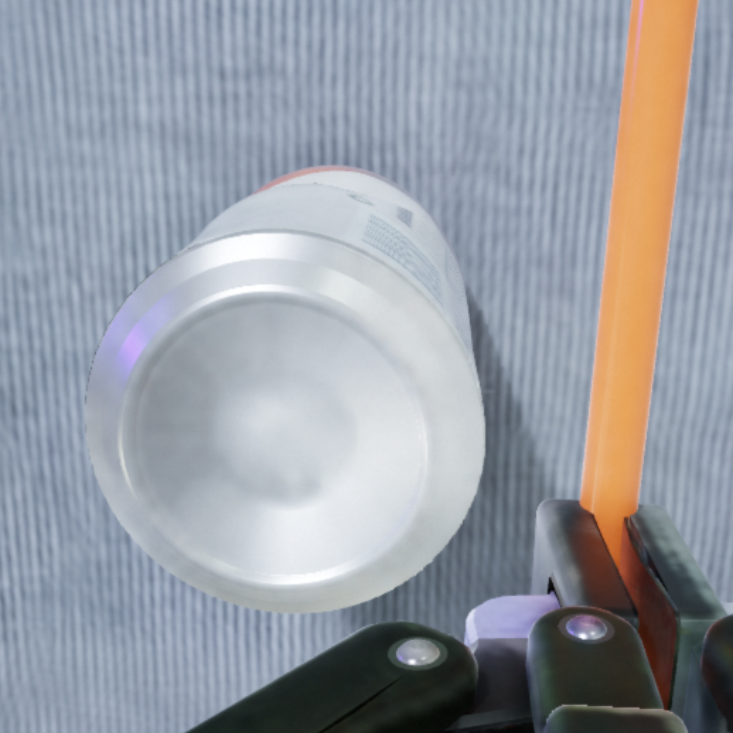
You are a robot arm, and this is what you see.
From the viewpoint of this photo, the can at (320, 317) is 7.3 in away.
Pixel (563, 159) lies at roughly 11.7 in from the camera.
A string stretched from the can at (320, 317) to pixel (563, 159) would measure 5.2 in.
